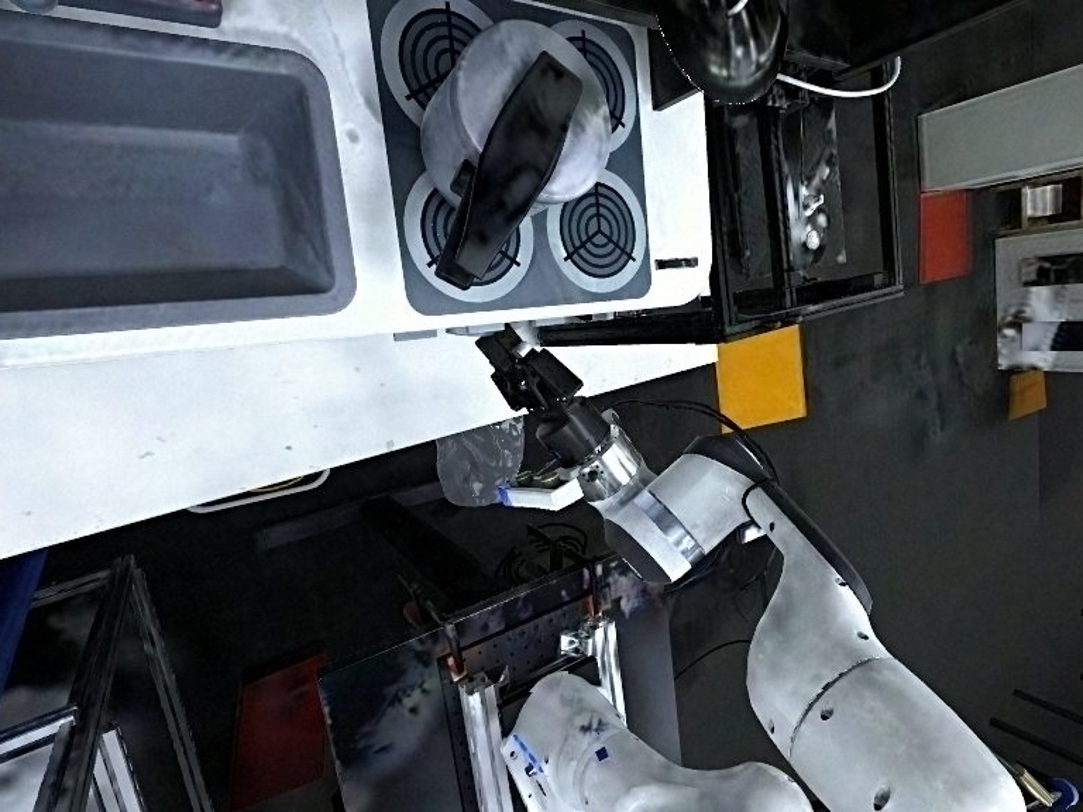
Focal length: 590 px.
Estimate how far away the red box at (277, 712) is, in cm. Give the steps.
True size ≈ 38.0 cm
Edge pixels: (274, 796), (280, 655)
Size in pixels = √((280 - 274)² + (796 - 655)²) = 141 px
Distance from the camera = focal length × true size / size in pixels = 590 × 38.0 / 141 = 159.0 cm
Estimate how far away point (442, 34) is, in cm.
47.3
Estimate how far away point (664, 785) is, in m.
0.686
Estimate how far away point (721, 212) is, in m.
0.715
